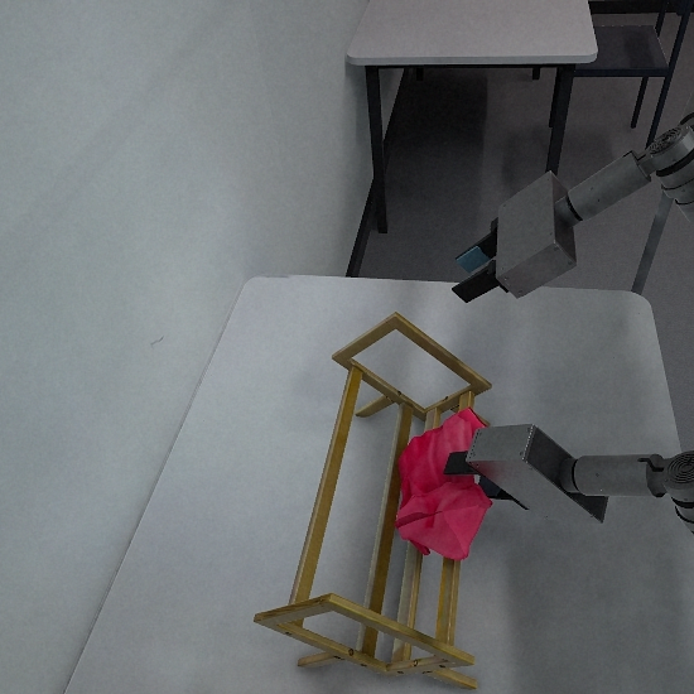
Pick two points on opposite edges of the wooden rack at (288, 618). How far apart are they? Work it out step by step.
Physical size ≈ 43.8 cm
Edges: (363, 667), (410, 322)
Apparent size = √((410 − 363)² + (667 − 322)²) = 348 px
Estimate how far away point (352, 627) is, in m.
0.80
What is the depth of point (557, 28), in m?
2.04
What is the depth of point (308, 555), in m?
0.73
